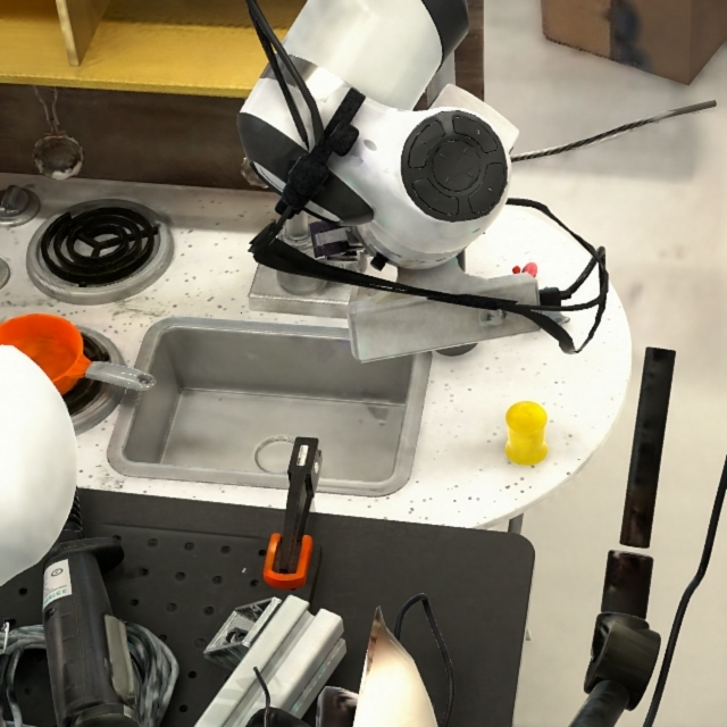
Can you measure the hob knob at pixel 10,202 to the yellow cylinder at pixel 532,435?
The distance is about 0.57 m.
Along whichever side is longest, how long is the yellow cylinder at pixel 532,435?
Around 0.05 m, longest side.
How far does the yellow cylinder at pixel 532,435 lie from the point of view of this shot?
Its depth is about 1.48 m.
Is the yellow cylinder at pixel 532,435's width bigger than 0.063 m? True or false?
False
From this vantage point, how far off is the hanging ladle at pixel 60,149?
Looks like 1.70 m.
